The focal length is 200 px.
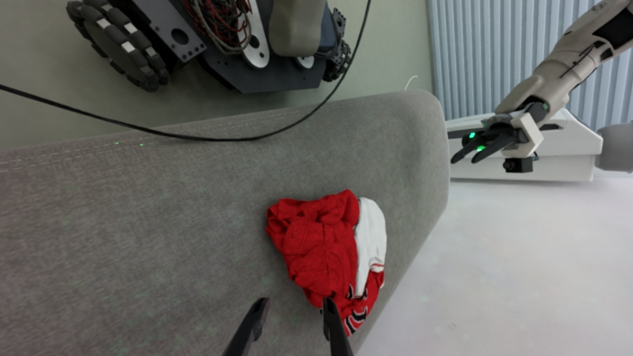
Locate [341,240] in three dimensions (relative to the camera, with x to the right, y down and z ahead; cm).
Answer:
(3.0, 7.3, 23.7)

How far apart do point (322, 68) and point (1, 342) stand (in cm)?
71.2

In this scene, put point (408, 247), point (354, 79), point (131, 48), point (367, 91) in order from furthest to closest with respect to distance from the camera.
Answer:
point (367, 91)
point (354, 79)
point (408, 247)
point (131, 48)

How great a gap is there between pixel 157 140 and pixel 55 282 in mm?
130

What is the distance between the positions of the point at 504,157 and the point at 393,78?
30.07 inches

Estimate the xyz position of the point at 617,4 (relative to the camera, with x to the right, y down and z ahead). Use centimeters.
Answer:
(48.2, -27.8, 31.1)

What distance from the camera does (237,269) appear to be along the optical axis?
20.1cm

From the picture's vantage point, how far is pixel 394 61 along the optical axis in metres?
1.255

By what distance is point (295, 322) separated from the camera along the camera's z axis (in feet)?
0.818

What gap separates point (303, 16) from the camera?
40.1cm

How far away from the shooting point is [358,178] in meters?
0.346

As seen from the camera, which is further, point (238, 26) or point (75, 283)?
point (238, 26)

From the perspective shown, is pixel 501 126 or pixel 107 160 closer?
pixel 107 160

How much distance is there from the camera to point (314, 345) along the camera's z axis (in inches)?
10.87

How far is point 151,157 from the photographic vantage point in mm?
185

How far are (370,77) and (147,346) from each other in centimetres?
122.3

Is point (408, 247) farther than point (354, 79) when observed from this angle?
No

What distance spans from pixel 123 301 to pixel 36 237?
0.225 ft

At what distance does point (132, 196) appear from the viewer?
0.533 feet

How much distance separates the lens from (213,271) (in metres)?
0.187

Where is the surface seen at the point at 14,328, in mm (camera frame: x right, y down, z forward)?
(-180, 90, 119)

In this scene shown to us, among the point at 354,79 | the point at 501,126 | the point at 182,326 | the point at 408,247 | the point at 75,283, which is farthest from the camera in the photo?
the point at 354,79

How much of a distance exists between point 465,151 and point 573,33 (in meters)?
0.261
